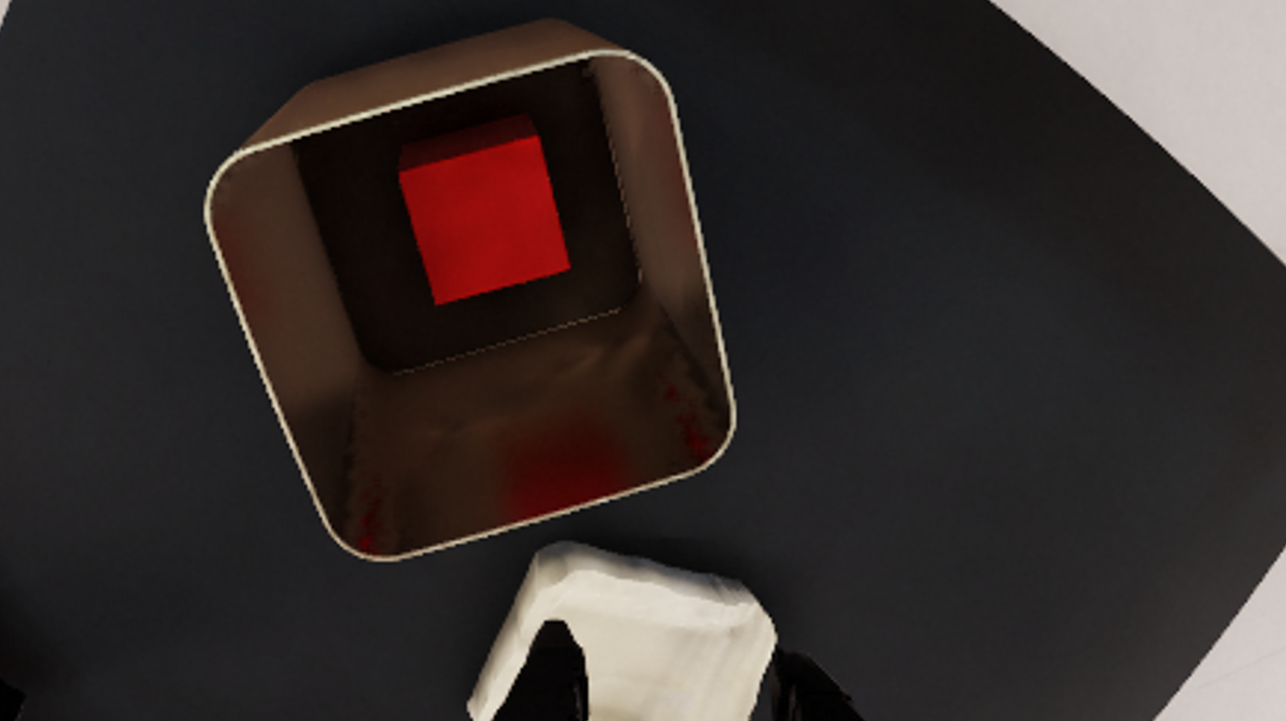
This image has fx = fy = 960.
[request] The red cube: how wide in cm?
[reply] 2.9 centimeters
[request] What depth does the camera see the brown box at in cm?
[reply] 19.3 centimeters
